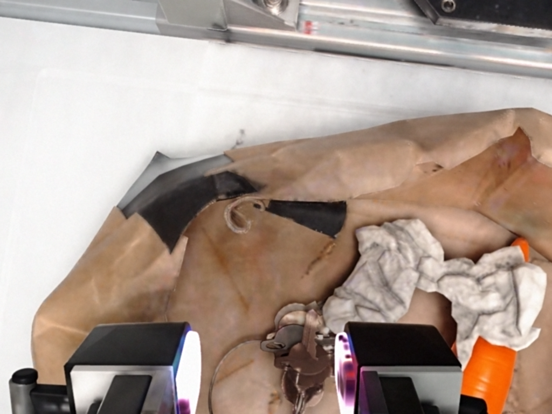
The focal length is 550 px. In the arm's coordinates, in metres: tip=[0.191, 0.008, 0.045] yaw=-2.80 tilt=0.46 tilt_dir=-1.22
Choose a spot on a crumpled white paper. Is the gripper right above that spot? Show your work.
Crumpled white paper: pixel (391, 253)
Going straight down, the gripper lands at: (272, 315)
Error right in the picture ≈ 0.057 m
Error up in the picture ≈ 0.031 m
Picture right, in the arm's axes = (cos(yaw), sin(yaw)) = (cos(-2.80), sin(-2.80)) = (-0.942, -0.335)
Picture up, in the arm's axes = (-sin(yaw), cos(yaw)) = (0.335, -0.942)
Move = error right × picture right + error up × picture up = 0.057 × (-0.942, -0.335) + 0.031 × (0.335, -0.942) = (-0.043, -0.048) m
New position = tip + move = (0.191, 0.008) + (-0.043, -0.048) = (0.148, -0.040) m
Distance to move = √((-0.043)² + (-0.048)²) = 0.064 m
Lined up (within 0.02 m)? 0.064 ≥ 0.02, so no
